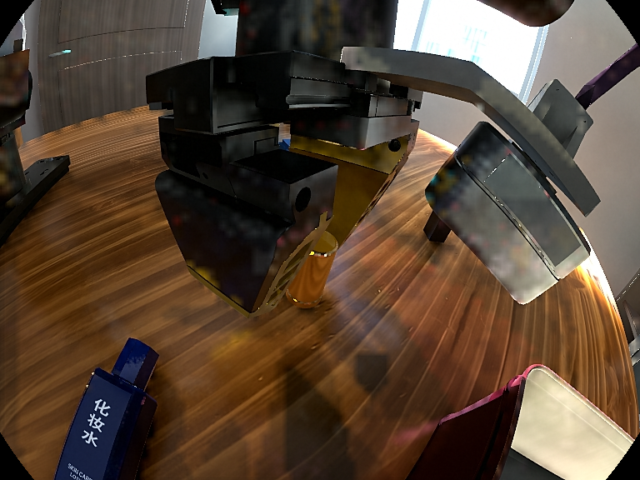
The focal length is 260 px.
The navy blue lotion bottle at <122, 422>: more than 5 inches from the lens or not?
nope
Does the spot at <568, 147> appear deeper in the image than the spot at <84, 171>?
nope
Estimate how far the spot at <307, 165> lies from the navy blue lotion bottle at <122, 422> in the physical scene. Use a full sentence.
The distance separating the navy blue lotion bottle at <122, 422> and the spot at <307, 165> is roughly 4.2 inches.
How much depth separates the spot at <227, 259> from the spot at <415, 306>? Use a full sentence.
With the spot at <227, 259> set to zero depth, the spot at <415, 306> sits at 3.5 inches.
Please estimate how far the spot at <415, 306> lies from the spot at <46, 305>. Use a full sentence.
The estimated distance from the spot at <46, 305> to the spot at <415, 306> is 9.4 inches.
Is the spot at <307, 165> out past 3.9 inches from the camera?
nope
